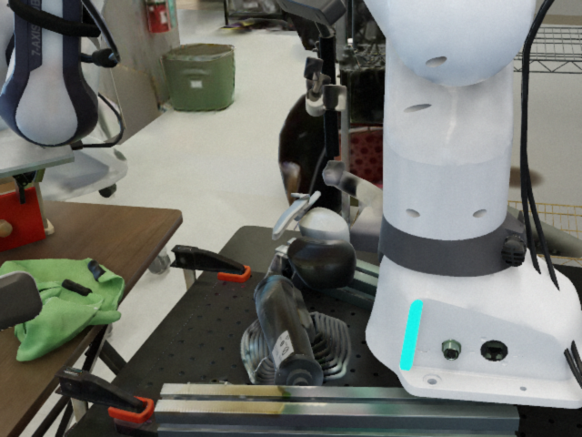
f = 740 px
Estimate how far from the lens the dark grey cylinder @ (280, 342) is. In meters, please. Tell me briefly.
Looks like 0.757 meters.
Give an estimate of the distance between the spot at (2, 429) and the spot at (545, 337). In meters, please. Tell me briefly.
approx 0.540 meters
For this image, determine the depth of the spot at (20, 392). In meters, please. Tell me briefly.
I'd say 0.807 meters.
How far do you reckon the spot at (436, 70) is from the dark grey cylinder @ (280, 342) (meters)? Tell me briefly.
About 0.360 meters.
The spot at (307, 235): less than 1.4 meters from camera?
Yep.
Now find how far the spot at (386, 17) is from the spot at (307, 235). In meters, please. Tell me briefly.
Just about 0.428 meters.
